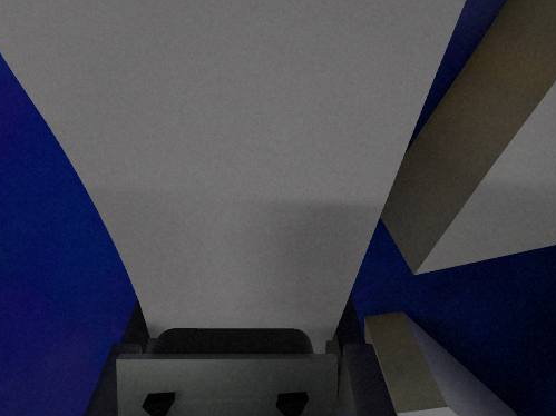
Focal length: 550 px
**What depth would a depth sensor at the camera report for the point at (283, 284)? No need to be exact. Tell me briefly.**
0.13 m from the camera.

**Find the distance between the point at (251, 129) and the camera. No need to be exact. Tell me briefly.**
About 0.12 m from the camera.

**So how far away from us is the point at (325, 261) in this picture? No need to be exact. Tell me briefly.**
Depth: 0.13 m.

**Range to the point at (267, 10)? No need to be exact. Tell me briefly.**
About 0.11 m from the camera.

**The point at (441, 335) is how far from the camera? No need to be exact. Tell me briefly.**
0.45 m.

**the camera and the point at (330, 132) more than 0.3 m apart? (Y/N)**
N

